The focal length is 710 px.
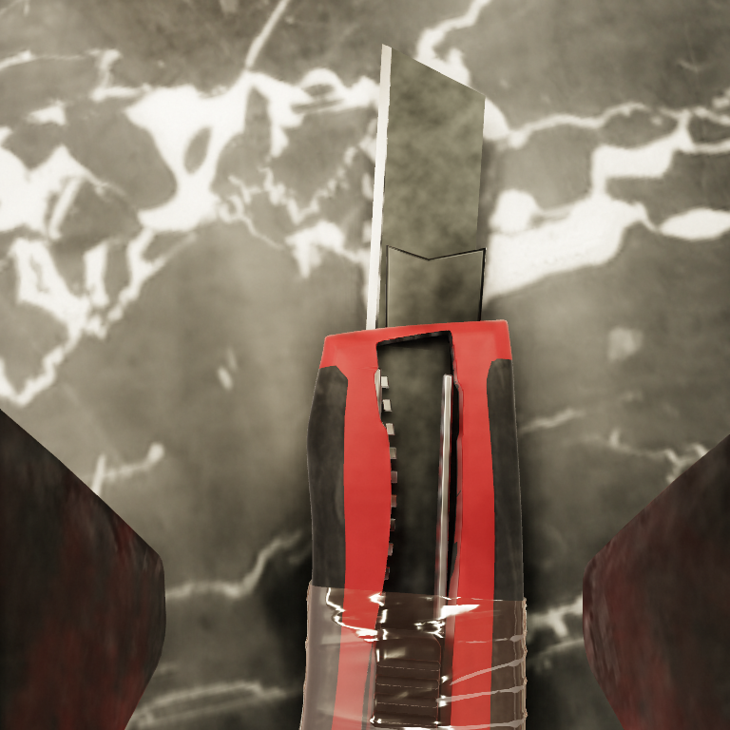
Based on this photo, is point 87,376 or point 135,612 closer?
point 135,612

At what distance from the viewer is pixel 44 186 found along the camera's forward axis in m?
0.13

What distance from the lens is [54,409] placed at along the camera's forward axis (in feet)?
0.41

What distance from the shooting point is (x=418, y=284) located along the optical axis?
114 mm

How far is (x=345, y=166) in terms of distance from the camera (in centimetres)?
13.1

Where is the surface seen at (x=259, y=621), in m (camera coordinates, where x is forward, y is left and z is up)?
(0.120, 0.018, -0.043)

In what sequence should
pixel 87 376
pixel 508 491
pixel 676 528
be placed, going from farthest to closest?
1. pixel 87 376
2. pixel 508 491
3. pixel 676 528

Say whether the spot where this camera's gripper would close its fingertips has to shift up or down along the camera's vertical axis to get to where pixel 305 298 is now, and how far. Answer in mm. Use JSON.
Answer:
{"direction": "up", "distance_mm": 35}

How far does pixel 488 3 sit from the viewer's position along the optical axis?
0.14 meters

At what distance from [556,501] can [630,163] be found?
6.3 cm

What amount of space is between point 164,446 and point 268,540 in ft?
0.08

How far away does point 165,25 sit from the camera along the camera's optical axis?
13.6cm

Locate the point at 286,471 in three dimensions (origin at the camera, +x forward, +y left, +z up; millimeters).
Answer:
(123, 14, -19)

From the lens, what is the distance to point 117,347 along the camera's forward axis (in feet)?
0.42

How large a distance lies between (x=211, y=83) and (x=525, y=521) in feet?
0.32

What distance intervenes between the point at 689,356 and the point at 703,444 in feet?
0.05

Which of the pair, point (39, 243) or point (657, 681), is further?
point (39, 243)

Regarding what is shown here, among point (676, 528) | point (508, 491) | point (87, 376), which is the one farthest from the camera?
point (87, 376)

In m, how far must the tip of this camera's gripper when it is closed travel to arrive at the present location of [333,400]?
0.03

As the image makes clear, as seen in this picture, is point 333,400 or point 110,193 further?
point 110,193

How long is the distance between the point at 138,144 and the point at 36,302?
3.5 centimetres

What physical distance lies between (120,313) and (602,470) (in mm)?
90

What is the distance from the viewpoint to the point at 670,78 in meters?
0.13

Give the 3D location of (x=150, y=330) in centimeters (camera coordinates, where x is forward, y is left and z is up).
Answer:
(12.8, 3.9, 0.6)

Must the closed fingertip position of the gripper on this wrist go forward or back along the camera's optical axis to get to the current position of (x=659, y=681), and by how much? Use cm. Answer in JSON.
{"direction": "back", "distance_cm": 2.0}

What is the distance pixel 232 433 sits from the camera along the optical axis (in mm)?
124

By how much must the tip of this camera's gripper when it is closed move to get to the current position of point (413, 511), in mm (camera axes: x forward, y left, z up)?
(19, -6, 0)
